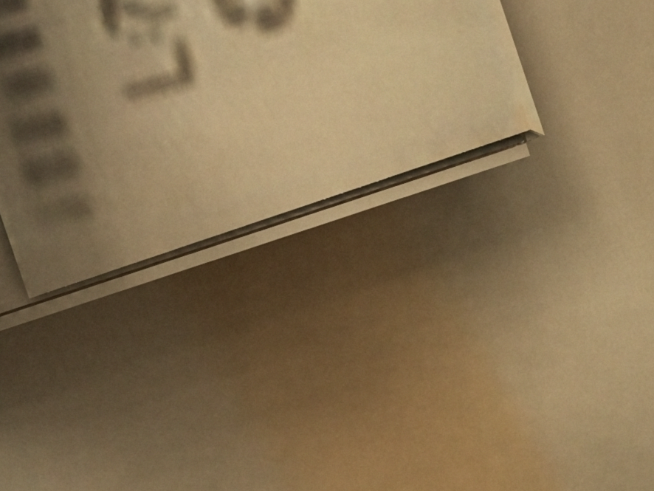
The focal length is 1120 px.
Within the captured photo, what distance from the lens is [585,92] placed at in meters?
0.285

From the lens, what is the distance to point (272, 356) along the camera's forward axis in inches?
11.17

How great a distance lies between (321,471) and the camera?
0.932 feet

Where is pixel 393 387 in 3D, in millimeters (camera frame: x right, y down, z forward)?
(17, 36, 285)

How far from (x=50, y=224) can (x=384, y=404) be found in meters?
0.113

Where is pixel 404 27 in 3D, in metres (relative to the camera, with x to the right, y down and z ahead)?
(0.014, -0.039, 0.203)

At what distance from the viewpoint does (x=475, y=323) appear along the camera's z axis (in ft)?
0.935

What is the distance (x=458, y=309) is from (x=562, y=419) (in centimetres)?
3.9

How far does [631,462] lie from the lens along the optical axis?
286mm

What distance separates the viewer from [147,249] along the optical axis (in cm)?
20.3

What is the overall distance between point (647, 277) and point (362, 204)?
0.112m

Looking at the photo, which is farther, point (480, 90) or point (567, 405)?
point (567, 405)

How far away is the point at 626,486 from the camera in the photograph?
0.939 feet

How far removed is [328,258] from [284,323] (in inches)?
0.77

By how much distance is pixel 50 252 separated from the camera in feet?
0.665

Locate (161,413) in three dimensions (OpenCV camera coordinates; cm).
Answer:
(-4.1, 4.2, 28.3)

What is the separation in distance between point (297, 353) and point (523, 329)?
2.29 inches

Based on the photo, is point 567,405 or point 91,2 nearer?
point 91,2

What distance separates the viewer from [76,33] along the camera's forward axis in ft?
0.662

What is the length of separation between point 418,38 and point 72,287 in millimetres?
77

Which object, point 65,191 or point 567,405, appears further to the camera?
point 567,405
